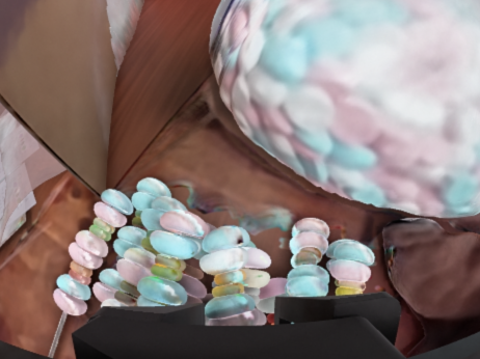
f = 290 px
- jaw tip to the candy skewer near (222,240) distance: 38 mm.
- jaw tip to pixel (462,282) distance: 166 mm.
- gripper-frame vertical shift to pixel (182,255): Up 27 mm.
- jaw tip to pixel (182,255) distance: 41 mm.
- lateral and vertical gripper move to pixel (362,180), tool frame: Right 75 mm; up 66 mm.
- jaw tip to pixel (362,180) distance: 104 mm.
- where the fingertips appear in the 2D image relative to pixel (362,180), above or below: Below.
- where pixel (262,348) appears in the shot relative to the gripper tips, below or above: Below.
